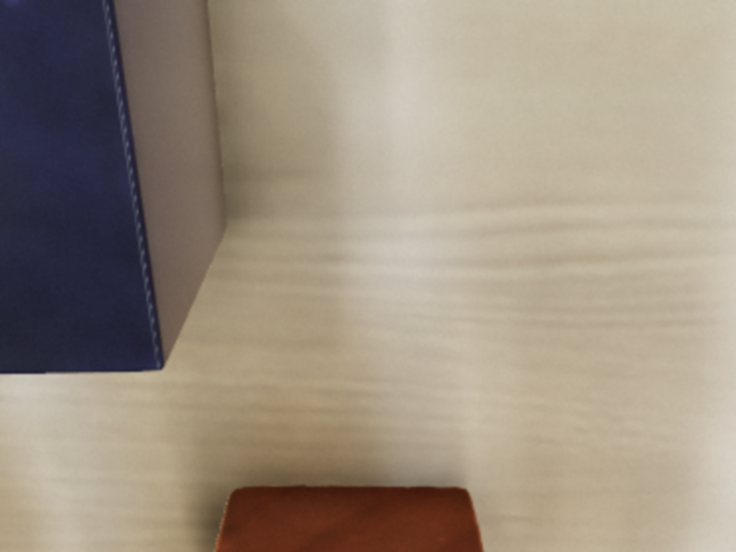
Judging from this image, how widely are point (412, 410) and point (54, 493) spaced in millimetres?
77

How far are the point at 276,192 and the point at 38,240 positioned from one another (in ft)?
0.181

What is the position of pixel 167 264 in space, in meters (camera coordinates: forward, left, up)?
(0.083, 0.023, 0.001)

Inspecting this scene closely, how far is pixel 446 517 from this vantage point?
140 millimetres

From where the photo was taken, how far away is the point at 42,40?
68mm

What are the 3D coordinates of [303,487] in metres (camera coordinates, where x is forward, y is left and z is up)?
(0.147, 0.013, -0.044)

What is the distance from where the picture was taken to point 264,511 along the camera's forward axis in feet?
0.459

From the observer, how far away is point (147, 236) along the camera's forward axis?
0.248ft

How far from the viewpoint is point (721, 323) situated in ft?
0.450

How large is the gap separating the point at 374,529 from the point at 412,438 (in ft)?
0.064

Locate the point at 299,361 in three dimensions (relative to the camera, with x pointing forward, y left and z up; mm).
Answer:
(138, 13, -16)

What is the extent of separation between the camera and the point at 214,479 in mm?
148

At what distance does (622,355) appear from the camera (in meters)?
0.139

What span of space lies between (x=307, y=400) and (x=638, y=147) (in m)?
0.074

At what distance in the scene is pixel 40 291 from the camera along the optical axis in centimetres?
7.7

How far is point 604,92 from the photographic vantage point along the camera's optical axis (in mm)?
121

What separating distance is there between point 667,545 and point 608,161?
3.45 inches

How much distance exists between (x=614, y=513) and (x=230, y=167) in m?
0.106
